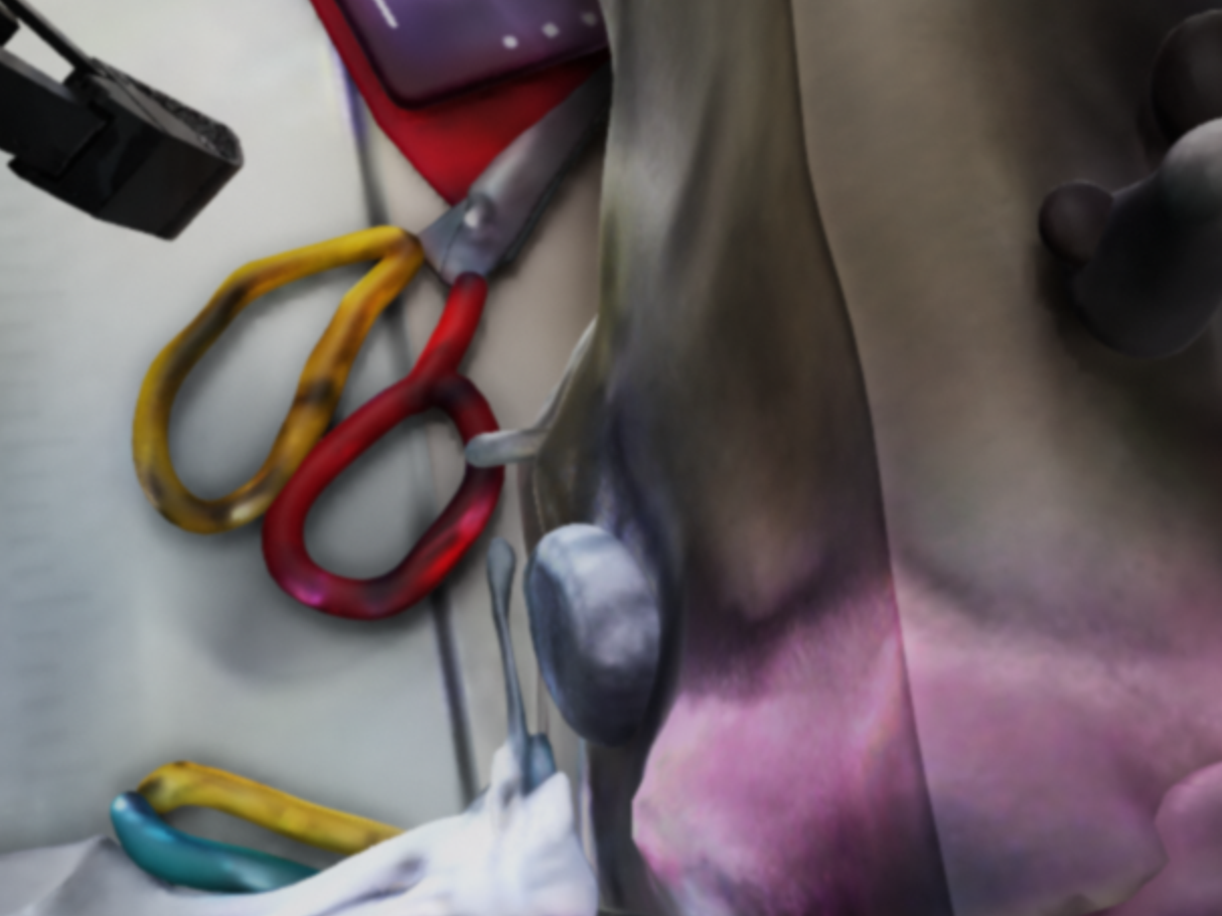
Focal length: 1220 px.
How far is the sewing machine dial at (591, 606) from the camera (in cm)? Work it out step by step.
Real span ≈ 5.1 cm
Endpoints: (578, 523), (615, 748)
Span in pixels = √((615 - 578)² + (748 - 523)²) = 228 px
Distance from the camera = focal length × real span / span in pixels = 1220 × 5.1 / 228 = 27.3 cm
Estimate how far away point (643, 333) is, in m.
0.250
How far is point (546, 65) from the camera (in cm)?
45.4
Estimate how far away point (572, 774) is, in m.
0.327
